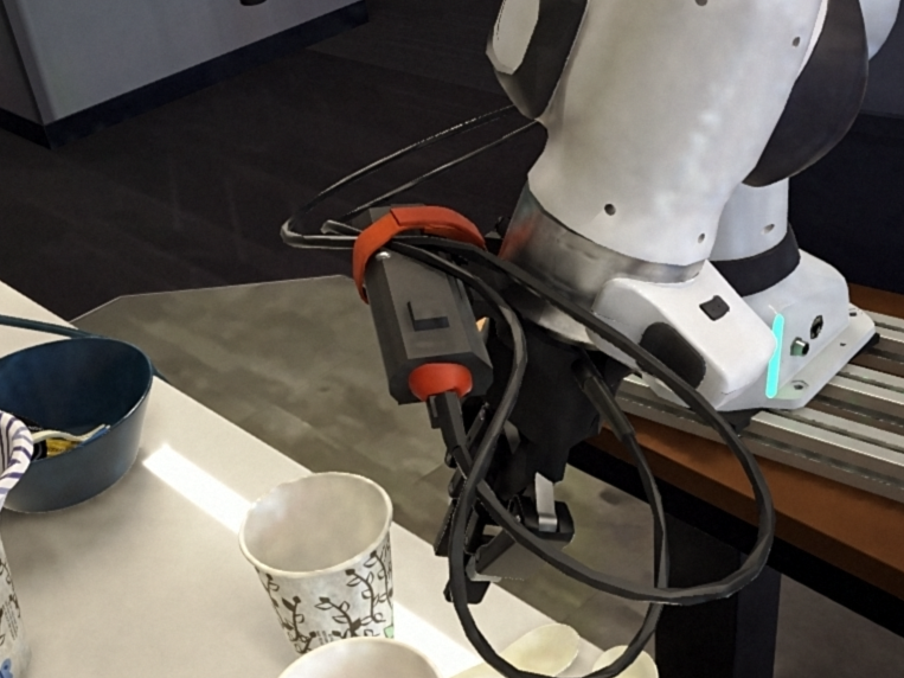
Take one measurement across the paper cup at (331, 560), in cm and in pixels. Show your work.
Real span: about 7.6 cm
Edges: (258, 576), (390, 548)
Span in pixels = sqrt((390 - 258)^2 + (576 - 548)^2) = 135 px
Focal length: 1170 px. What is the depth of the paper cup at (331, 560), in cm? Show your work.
Distance from the camera = focal length * real span / span in pixels = 1170 * 7.6 / 135 = 65.9 cm
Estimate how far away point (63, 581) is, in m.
0.83
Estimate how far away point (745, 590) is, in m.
1.18
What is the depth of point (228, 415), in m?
2.54
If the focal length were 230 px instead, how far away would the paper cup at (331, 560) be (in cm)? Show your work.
Distance from the camera = focal length * real span / span in pixels = 230 * 7.6 / 135 = 12.9 cm
